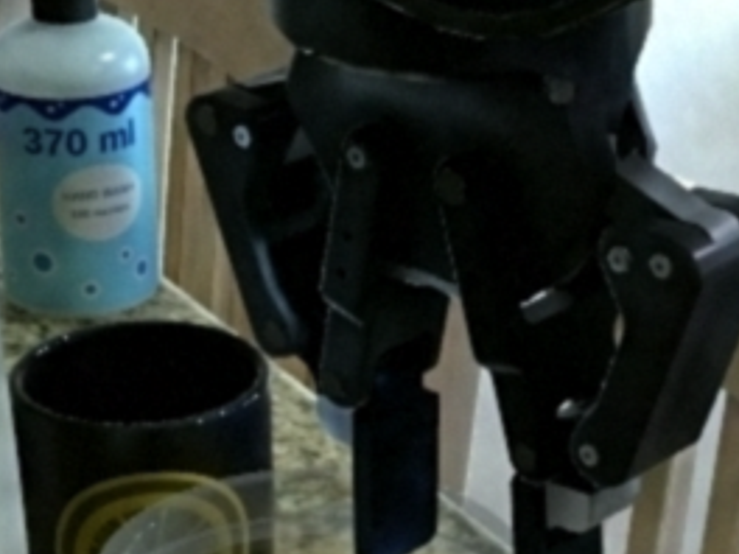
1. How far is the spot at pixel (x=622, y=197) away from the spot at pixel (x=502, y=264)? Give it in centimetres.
2.8
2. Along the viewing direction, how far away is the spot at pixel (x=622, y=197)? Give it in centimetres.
48.3
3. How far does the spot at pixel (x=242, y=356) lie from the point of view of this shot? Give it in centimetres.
85.0
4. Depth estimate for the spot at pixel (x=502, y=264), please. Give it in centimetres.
49.5
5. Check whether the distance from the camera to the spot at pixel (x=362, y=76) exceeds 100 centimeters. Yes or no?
No.
